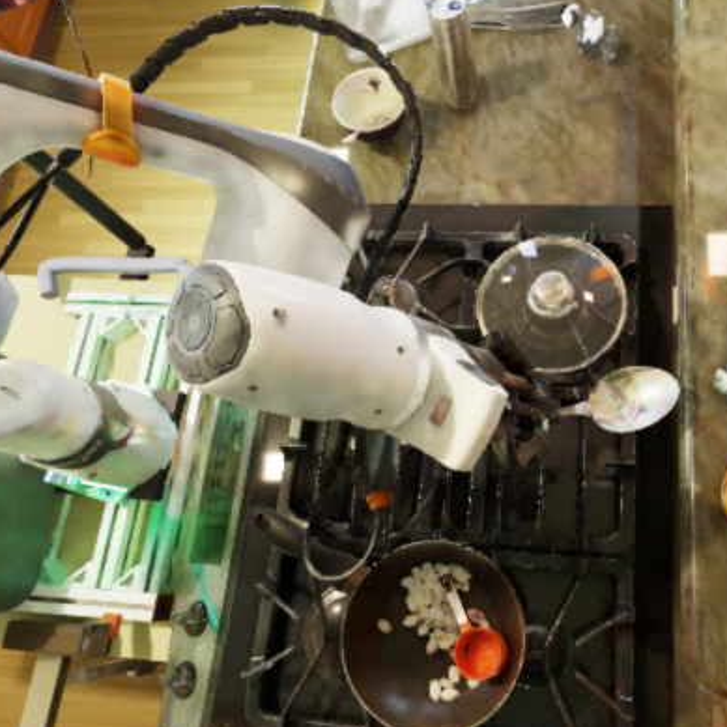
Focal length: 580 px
Question: From where this photo was taken, how far away is the pan at x=397, y=677? Tell me briefly.
Answer: Depth: 61.6 centimetres.

Question: Estimate depth: the metal spoon at x=623, y=406. Tell me briefly.
Answer: Depth: 54.1 centimetres.

Question: Which one is less deep in the scene, pixel x=137, y=260 or the stove grate at x=255, y=673? Tell me briefly.
Answer: The stove grate at x=255, y=673 is in front.

Question: Compute the depth of pixel x=529, y=520 in camera coordinates. Tell me briefly.
Answer: It's about 68.8 centimetres away.

Question: pixel x=348, y=356 vs pixel x=92, y=327, which is further away
Tell me briefly.
Answer: I'd go with pixel x=92, y=327.

Question: i need the depth for pixel x=425, y=574
Tell me briefly.
Answer: It's 64.1 centimetres away.

Question: More than 70 centimetres between the camera and pixel x=148, y=434? Write 1 for yes and 0 for no.
Answer: 1

